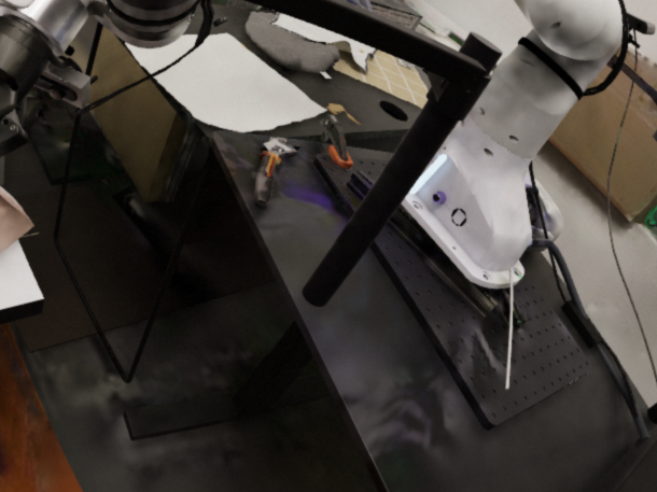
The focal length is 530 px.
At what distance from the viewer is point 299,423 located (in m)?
1.35

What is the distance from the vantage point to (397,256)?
69.5cm

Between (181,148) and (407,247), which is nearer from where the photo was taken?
(407,247)

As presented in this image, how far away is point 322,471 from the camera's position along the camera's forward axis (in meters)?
1.28

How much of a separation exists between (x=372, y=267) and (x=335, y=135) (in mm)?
245

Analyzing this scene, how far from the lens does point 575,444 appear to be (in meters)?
0.62

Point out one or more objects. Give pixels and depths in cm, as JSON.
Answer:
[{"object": "dark grey towel", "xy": [289, 53], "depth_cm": 100.6}, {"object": "white towel", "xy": [220, 102], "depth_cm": 80.9}]

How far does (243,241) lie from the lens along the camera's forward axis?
1.73 metres

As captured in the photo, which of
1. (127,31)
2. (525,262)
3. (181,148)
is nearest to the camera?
(127,31)

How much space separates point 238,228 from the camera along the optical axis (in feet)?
3.21

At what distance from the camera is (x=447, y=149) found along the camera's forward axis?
687 millimetres

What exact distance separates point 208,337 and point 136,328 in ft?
0.66

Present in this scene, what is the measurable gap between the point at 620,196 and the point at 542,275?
2.708 feet

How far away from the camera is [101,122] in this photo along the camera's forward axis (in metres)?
1.79

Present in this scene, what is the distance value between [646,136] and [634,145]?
0.05m

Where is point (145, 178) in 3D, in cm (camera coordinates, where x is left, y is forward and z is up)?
(57.6, 160.2, 21.5)

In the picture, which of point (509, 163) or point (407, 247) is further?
point (407, 247)

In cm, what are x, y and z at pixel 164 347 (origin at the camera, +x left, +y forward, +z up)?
(42.1, 131.3, -26.6)
